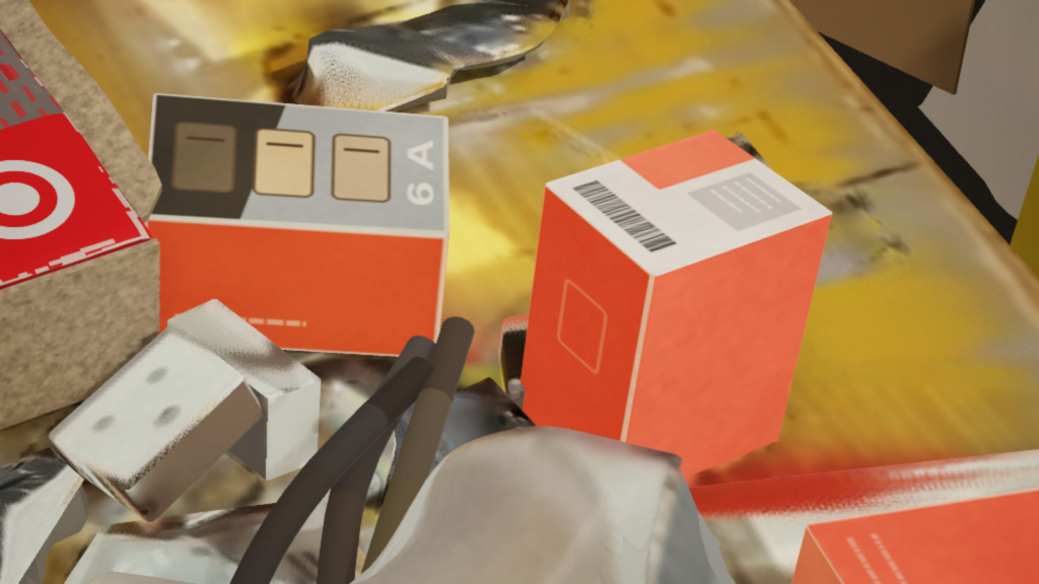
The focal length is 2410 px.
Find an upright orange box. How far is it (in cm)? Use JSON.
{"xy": [650, 252], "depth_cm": 62.1}
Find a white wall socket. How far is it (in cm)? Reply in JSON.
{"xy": [177, 402], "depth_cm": 64.4}
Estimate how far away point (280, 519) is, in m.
0.61
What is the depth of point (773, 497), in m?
0.68
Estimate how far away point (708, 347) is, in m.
0.65
